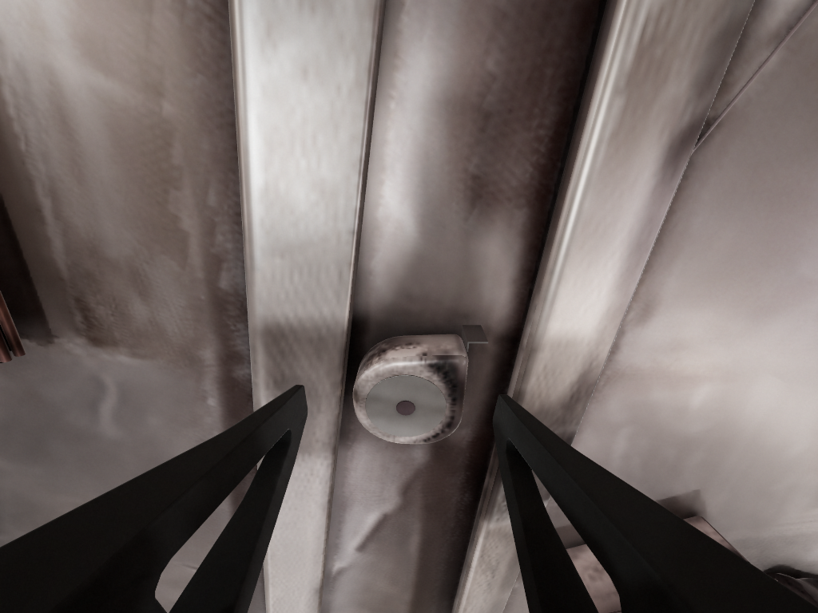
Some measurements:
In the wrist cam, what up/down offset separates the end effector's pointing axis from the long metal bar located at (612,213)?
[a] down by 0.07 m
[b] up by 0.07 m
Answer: b
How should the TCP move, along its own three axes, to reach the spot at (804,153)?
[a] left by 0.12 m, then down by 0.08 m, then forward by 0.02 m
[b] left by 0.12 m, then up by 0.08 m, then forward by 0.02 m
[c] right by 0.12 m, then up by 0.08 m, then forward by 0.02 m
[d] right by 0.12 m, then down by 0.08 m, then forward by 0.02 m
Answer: c
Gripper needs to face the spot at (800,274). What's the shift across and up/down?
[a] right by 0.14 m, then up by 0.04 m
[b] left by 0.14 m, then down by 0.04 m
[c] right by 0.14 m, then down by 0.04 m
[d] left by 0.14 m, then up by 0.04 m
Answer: a
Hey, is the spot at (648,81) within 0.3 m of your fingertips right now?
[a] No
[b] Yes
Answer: b
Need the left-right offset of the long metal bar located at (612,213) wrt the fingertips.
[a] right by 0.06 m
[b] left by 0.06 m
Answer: a
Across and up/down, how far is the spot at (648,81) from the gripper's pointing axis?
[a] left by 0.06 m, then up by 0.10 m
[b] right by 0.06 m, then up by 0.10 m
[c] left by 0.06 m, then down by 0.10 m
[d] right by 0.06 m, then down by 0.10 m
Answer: b
